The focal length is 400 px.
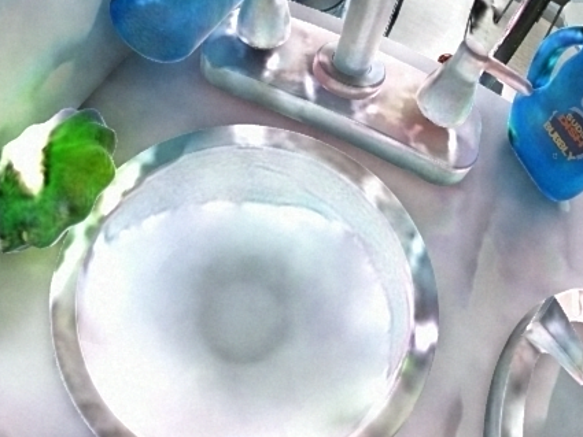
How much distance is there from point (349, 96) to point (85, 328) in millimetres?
161

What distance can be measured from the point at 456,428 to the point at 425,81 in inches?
6.20

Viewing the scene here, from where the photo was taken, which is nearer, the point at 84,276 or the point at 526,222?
the point at 84,276

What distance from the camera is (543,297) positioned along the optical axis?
18.2cm

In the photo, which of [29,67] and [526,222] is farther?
[526,222]

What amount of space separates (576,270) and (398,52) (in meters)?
0.170

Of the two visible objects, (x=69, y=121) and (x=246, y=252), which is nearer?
(x=69, y=121)

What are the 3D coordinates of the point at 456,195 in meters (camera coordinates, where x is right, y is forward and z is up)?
(0.085, 0.198, 0.012)

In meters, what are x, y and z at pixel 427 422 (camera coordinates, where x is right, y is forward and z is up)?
(0.059, 0.148, -0.083)

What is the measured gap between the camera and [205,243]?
0.717 ft

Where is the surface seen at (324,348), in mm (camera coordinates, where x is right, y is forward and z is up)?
(18, 204, -68)

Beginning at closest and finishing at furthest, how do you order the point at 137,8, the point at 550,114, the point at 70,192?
the point at 70,192 < the point at 137,8 < the point at 550,114

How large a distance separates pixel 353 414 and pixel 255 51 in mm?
181

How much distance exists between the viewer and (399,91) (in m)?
0.201

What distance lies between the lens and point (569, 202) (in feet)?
0.700

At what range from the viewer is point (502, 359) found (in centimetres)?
16.1

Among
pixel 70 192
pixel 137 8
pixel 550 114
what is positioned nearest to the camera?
pixel 70 192

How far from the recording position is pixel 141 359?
17.8cm

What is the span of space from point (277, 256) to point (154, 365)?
0.294 ft

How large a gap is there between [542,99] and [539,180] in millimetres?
46

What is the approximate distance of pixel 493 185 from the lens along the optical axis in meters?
0.206

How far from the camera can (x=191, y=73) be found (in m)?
0.207

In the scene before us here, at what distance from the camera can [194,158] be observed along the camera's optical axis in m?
0.186
